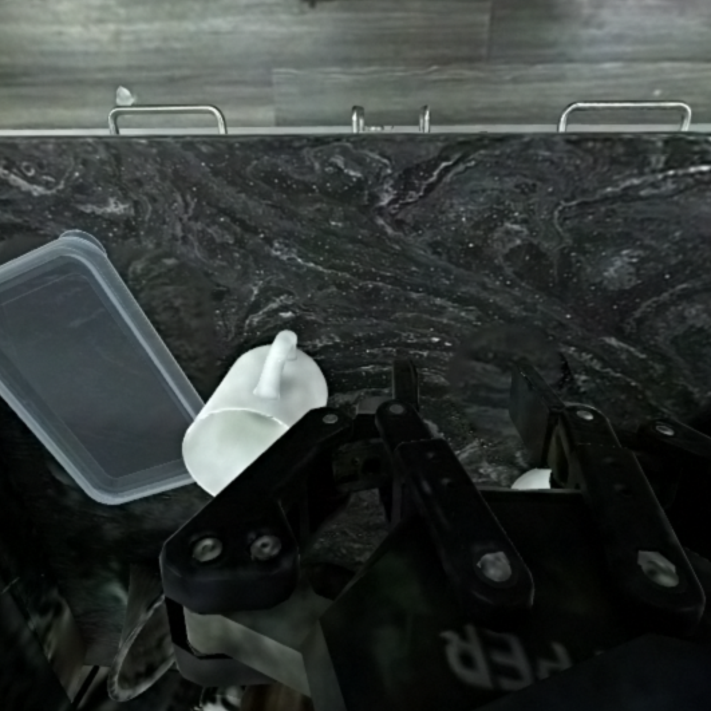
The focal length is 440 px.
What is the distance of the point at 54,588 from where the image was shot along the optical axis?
496 mm

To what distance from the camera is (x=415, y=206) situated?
10.82 inches

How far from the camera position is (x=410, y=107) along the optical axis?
991 mm

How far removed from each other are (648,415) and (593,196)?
18.2cm

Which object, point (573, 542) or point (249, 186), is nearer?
point (573, 542)

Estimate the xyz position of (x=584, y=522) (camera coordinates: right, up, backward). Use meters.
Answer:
(0.046, -0.032, -0.088)

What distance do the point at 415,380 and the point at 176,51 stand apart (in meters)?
1.183

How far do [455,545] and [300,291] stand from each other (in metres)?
0.255

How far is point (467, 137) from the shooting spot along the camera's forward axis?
10.07 inches

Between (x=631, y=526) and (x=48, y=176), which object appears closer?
(x=631, y=526)

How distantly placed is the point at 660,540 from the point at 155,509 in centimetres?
44.7

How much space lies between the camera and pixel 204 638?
8.1 cm

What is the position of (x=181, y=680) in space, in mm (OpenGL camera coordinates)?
(-204, -381, -562)

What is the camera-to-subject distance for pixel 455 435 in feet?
1.191

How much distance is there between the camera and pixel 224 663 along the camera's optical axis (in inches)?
3.27

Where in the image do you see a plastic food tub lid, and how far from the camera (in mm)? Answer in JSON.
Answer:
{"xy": [47, 315], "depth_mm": 337}

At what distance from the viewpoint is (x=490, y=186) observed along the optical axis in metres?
0.265

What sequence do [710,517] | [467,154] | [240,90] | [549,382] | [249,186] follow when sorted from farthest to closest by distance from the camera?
1. [240,90]
2. [549,382]
3. [249,186]
4. [467,154]
5. [710,517]
